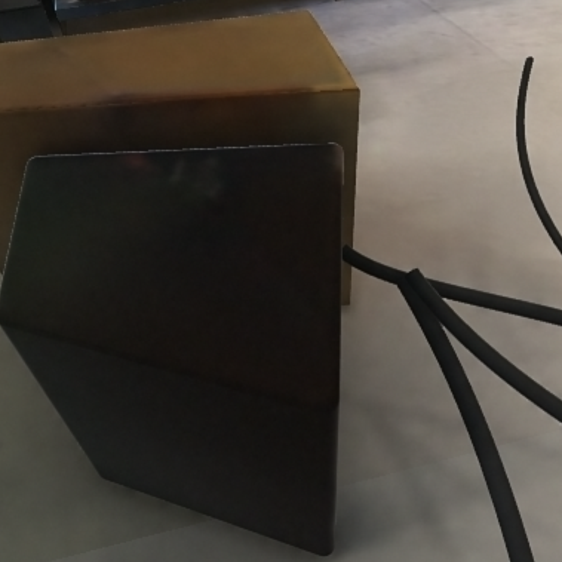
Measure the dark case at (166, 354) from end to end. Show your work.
Real size ≈ 15.3 cm
Edges: (164, 500), (170, 149)
Size in the image = √((170 − 164)² + (500 − 149)²) = 351 px
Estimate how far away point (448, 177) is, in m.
0.416
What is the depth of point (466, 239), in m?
0.367
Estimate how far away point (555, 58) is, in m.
0.535
